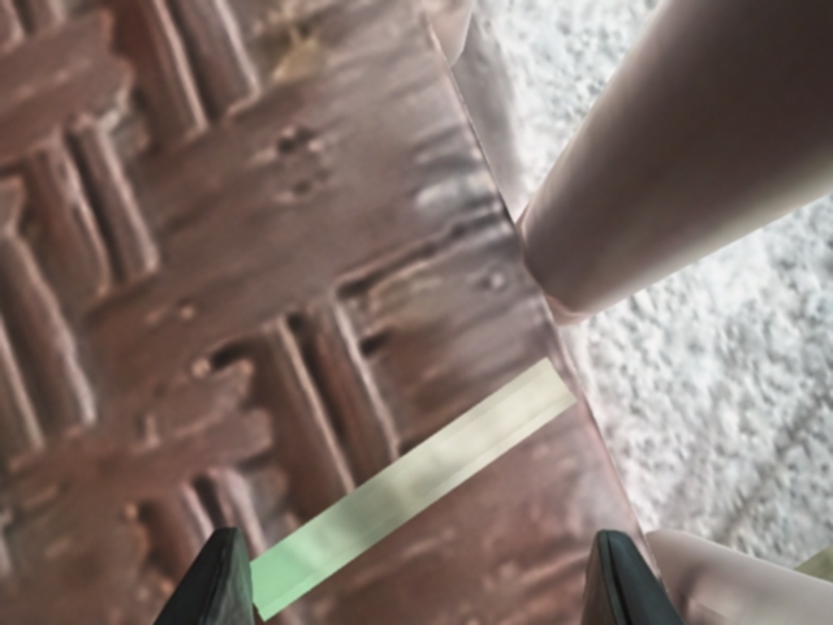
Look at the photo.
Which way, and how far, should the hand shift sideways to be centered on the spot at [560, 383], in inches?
The TCP must translate sideways to align with the spot at [560, 383], by 1 inch to the right.
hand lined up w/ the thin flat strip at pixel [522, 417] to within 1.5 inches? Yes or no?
Yes.
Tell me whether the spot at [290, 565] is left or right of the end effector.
In the photo, the spot at [290, 565] is found to the left of the gripper.
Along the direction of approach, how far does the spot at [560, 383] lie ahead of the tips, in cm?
For the fingertips to be even with the spot at [560, 383], the arm must advance 3 centimetres.
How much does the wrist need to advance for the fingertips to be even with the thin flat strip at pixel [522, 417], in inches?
The forward distance from the fingertips along the approach axis to the thin flat strip at pixel [522, 417] is 1 inch.
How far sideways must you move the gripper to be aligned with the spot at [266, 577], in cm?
To line the gripper up with the spot at [266, 577], it needs to move 2 centimetres to the left.
